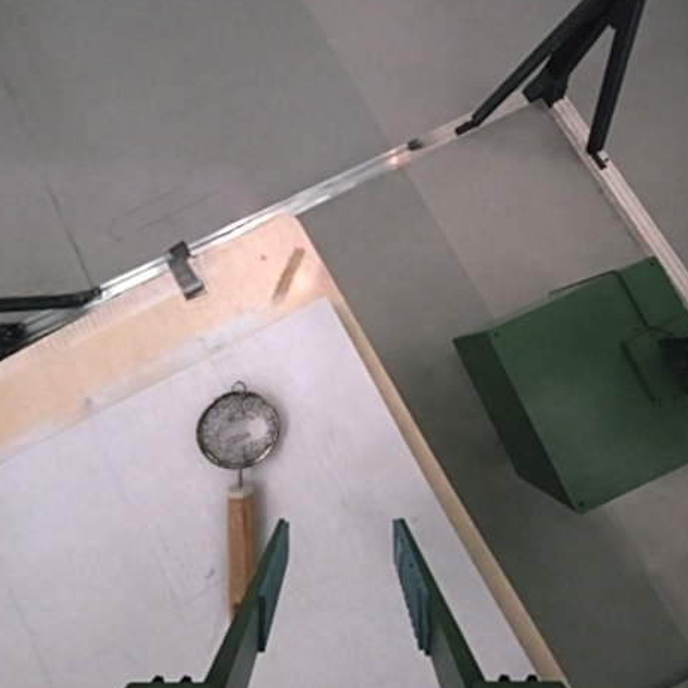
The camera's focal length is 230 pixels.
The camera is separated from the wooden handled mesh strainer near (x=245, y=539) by 18.1 cm.
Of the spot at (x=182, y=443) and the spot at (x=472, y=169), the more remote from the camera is the spot at (x=472, y=169).
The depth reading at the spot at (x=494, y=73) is 99.6 cm.
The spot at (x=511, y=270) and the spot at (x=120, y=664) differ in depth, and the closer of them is the spot at (x=120, y=664).
